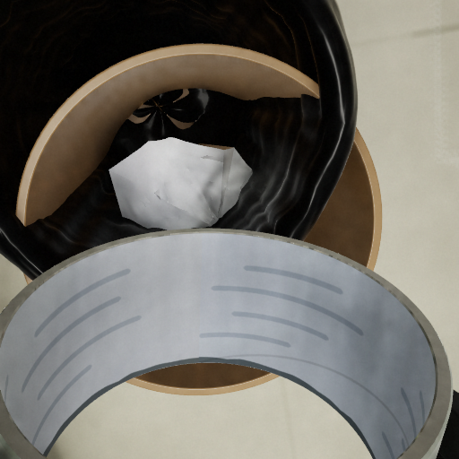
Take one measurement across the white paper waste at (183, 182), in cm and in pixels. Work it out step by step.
True size ≈ 11.7 cm
Opposite edges: (114, 187), (249, 179)
Size in pixels = √((249 − 114)² + (187 − 179)²) = 135 px
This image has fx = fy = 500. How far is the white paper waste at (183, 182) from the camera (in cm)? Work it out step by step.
Distance from the camera = focal length × true size / size in pixels = 500 × 11.7 / 135 = 43.3 cm
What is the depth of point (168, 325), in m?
0.14
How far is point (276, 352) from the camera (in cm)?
14.0
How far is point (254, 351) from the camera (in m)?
0.14
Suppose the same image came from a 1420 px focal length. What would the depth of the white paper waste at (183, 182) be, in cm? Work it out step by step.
Distance from the camera = focal length × true size / size in pixels = 1420 × 11.7 / 135 = 123.1 cm
